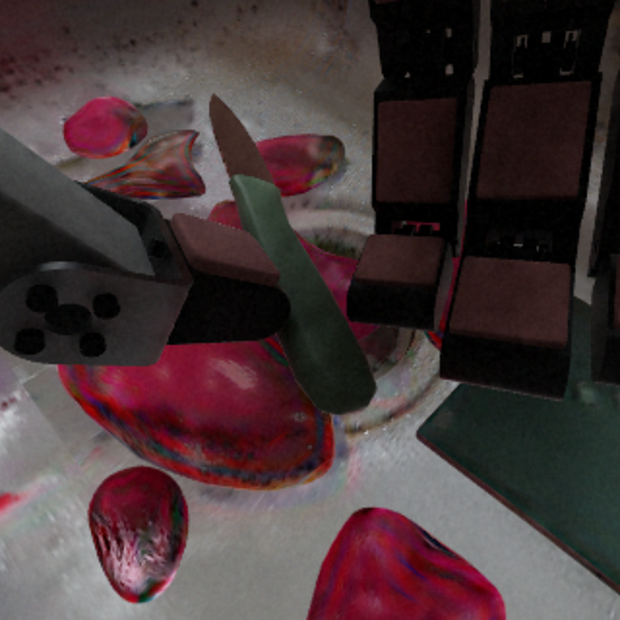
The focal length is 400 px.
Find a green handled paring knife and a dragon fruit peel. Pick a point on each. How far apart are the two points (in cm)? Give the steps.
Green handled paring knife: pixel (318, 334), depth: about 9.8 cm
Dragon fruit peel: pixel (138, 502), depth: about 11.5 cm
Difference across the image: about 7.3 cm
Depth difference = 11.5 - 9.8 = 1.7 cm
Distance = sqrt(difference across the image^2 + depth difference^2) = sqrt(7.3^2 + 1.7^2) = 7.5 cm
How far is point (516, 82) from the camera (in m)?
0.10
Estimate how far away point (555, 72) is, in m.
0.11
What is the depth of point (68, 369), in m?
0.13
